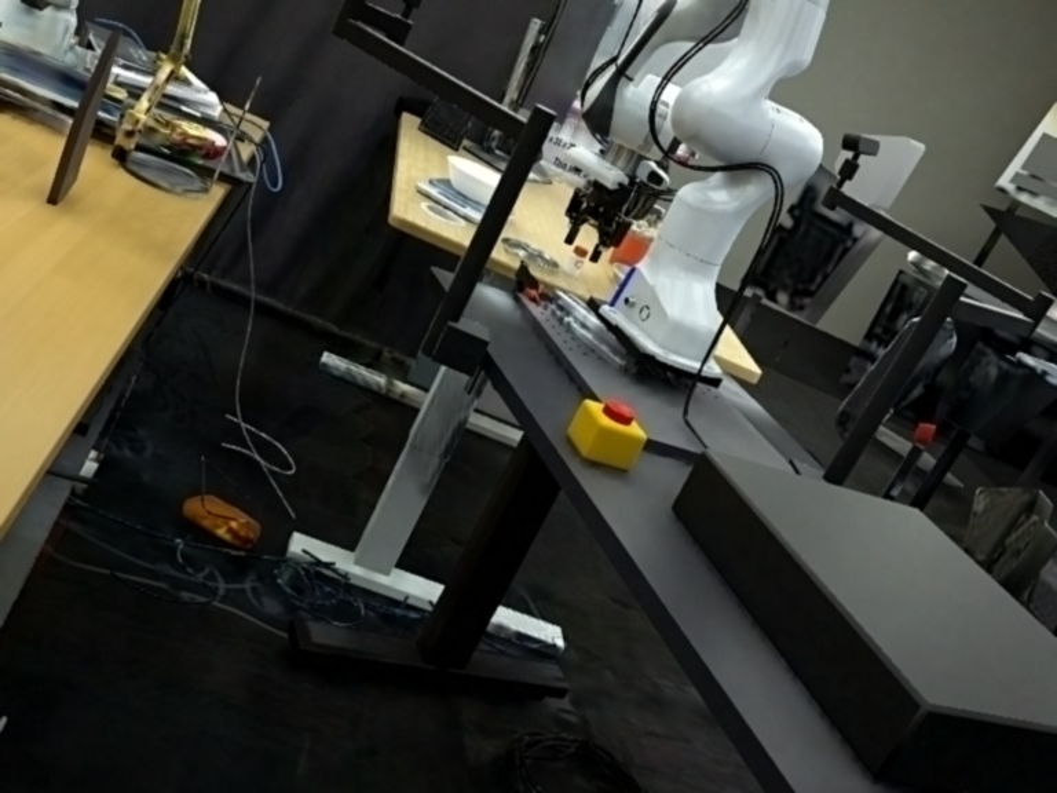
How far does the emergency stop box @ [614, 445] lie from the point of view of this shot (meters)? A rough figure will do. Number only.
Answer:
1.4
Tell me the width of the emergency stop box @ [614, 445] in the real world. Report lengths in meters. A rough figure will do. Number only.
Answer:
0.1
